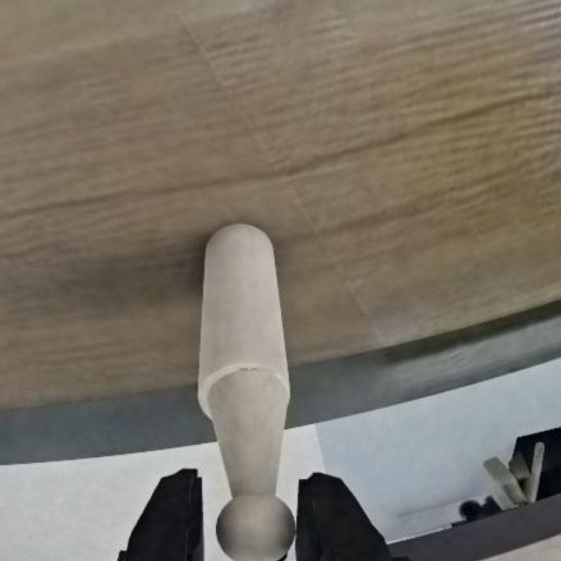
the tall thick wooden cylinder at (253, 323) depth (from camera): 212 mm
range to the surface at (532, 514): 201 mm
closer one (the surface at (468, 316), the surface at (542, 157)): The surface at (542, 157)
